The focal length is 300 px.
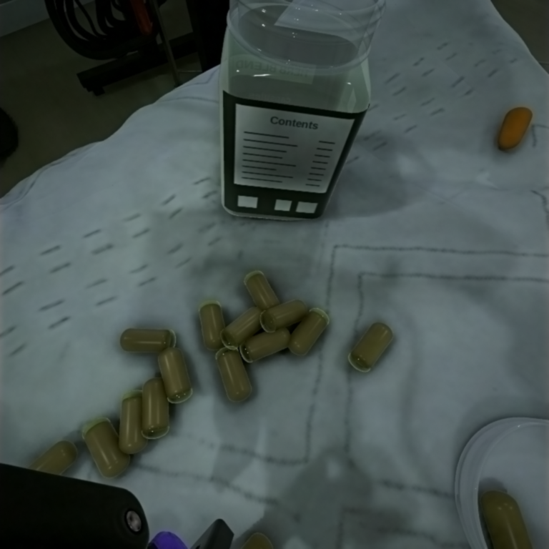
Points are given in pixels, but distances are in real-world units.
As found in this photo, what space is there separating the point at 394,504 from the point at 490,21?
0.343m

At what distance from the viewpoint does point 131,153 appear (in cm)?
21.0

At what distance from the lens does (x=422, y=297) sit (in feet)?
0.541

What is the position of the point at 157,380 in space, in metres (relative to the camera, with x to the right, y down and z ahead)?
(-0.058, 0.053, 0.150)

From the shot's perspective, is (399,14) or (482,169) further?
(399,14)

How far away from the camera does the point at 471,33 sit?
0.234m

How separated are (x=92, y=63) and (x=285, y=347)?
174.3 centimetres

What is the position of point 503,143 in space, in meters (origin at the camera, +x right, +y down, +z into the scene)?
(0.153, -0.088, 0.202)

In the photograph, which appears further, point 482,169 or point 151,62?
point 151,62

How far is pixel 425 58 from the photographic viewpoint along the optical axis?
232 mm

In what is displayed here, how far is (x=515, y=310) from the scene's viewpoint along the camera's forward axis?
15.2 centimetres

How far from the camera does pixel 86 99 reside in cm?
125.4

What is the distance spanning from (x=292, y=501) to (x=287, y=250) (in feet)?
0.418

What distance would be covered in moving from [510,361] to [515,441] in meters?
0.035

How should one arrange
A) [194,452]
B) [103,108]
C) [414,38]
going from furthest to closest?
1. [103,108]
2. [414,38]
3. [194,452]

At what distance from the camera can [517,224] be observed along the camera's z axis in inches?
6.93

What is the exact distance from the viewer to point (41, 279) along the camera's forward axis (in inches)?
6.61
